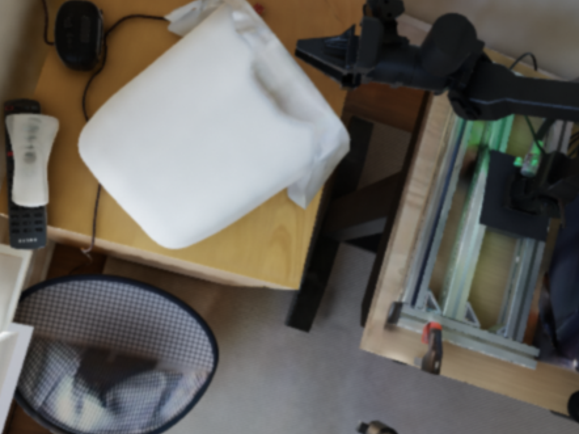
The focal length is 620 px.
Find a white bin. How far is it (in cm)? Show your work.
Pixel: (187, 134)
Opposite edges: (108, 193), (260, 92)
Size in pixels = √((260 − 108)² + (193 − 92)²) = 182 px
Physical size ≈ 23.7 cm
Distance from the camera = focal length × physical size ÷ size in pixels = 620 × 23.7 ÷ 182 = 80.7 cm
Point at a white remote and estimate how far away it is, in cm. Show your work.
Pixel: (29, 167)
Opposite edges: (32, 114), (32, 206)
Size in pixels = 206 − 114 = 92 px
Physical size ≈ 13.0 cm
Distance from the camera = focal length × physical size ÷ size in pixels = 620 × 13.0 ÷ 92 = 87.6 cm
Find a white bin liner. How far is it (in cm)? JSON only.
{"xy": [279, 85], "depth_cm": 82.1}
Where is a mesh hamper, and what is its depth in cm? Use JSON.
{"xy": [125, 345], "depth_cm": 121.9}
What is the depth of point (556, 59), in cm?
183.0
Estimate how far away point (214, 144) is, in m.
0.813
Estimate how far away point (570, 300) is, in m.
1.083
